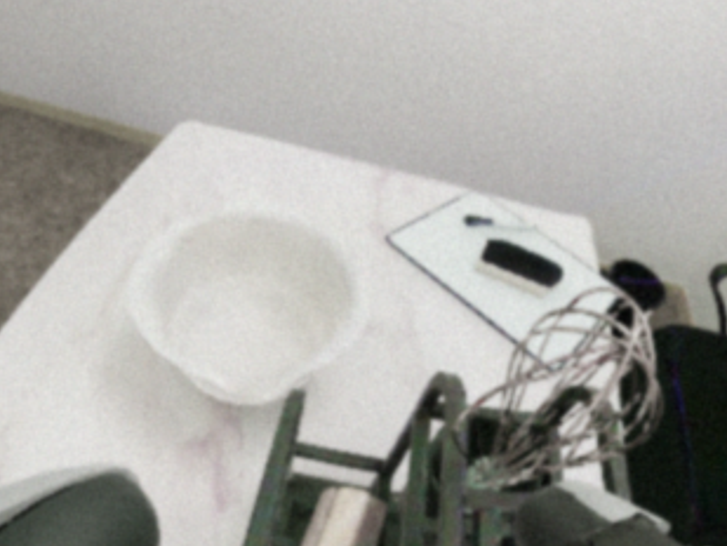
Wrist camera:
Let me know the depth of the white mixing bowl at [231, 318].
Around 56 cm
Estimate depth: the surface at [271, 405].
Around 51 cm
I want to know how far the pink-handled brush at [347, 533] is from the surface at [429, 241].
Around 47 cm
